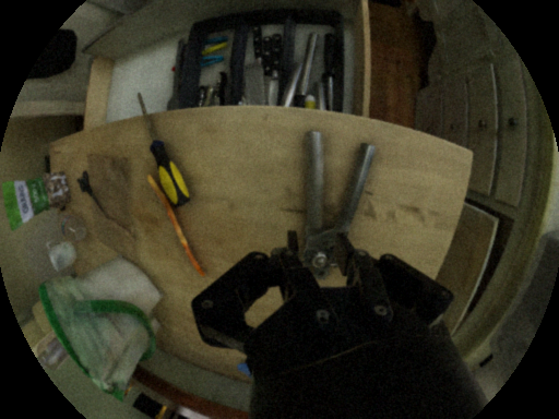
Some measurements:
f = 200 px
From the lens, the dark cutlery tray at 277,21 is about 29.1 cm away.
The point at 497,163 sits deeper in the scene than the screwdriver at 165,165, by 10.4 cm.
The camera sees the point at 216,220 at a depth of 25.0 cm.
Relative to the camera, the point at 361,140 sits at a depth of 19.2 cm.
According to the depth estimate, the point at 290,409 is 2.6 cm from the camera.
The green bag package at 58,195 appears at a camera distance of 27.5 cm.
